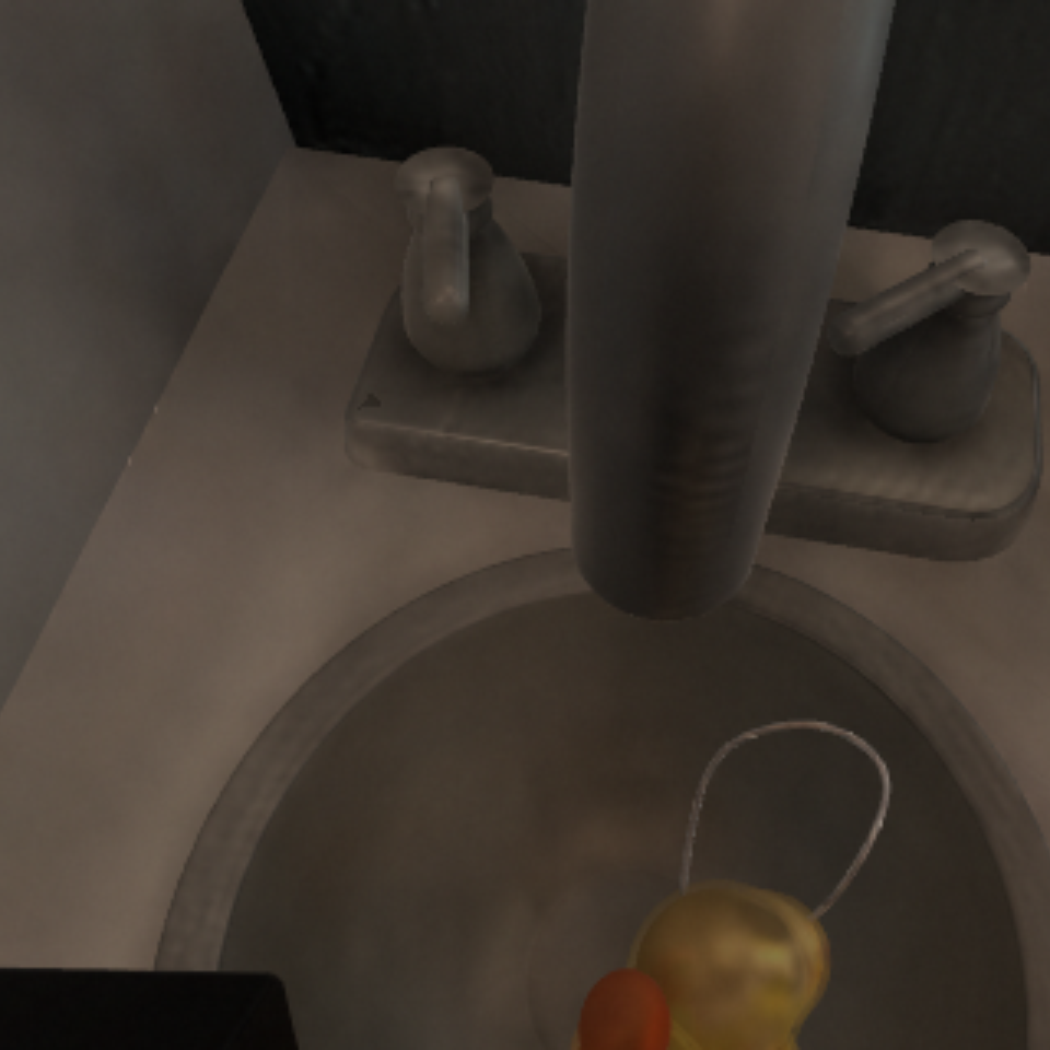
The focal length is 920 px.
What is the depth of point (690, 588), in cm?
9.0
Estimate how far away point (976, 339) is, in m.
0.175
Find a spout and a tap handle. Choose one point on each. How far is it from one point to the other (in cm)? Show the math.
Spout: at (664, 500), depth ≈ 7.5 cm
Tap handle: at (946, 378), depth ≈ 18.0 cm
Offset across the image ≈ 6.1 cm
Depth offset = 18.0 - 7.5 = 10.5 cm
Straight-line distance = sqrt(offset across the image^2 + depth offset^2) = sqrt(6.1^2 + 10.5^2) = 12.1 cm
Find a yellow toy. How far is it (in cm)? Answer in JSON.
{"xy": [677, 999], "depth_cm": 13.1}
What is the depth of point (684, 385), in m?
0.064
